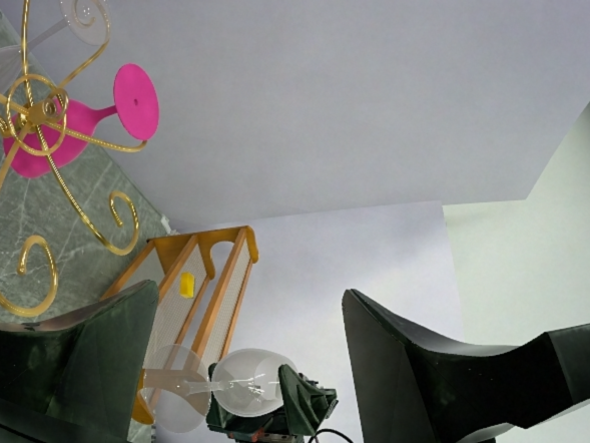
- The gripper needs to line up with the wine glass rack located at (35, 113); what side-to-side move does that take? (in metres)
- Left by 0.142 m.
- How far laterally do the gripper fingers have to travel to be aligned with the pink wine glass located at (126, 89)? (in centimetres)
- Left by 12.1 cm.
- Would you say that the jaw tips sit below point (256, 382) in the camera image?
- No.
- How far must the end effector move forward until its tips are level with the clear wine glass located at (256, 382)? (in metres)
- About 0.007 m.
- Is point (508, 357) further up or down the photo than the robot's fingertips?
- Down.
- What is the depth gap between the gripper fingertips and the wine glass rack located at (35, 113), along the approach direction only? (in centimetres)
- About 8.2 cm.
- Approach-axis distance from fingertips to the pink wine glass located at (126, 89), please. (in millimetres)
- About 179 mm.
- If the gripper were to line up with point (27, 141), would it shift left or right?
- Left.
